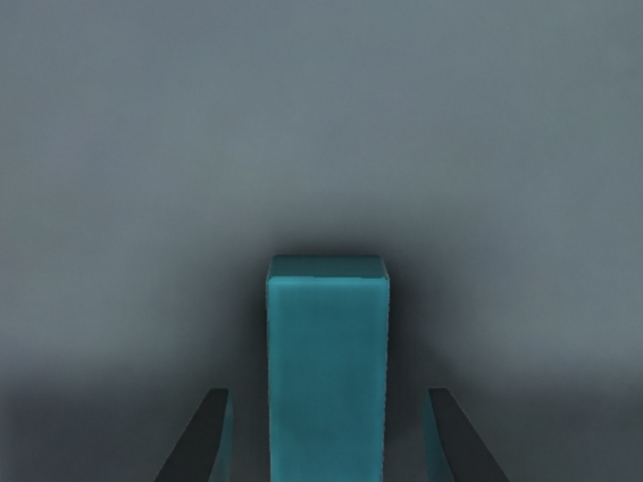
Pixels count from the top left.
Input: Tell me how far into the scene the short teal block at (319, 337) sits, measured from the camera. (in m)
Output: 0.130 m
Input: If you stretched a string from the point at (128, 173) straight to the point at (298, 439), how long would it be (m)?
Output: 0.072 m
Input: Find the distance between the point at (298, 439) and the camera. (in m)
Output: 0.138 m
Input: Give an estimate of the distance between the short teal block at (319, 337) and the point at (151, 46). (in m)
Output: 0.072 m
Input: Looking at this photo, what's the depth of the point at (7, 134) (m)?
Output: 0.132 m
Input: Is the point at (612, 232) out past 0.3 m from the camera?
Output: no
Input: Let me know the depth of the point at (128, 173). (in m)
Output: 0.135 m
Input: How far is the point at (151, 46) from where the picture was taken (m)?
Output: 0.126 m
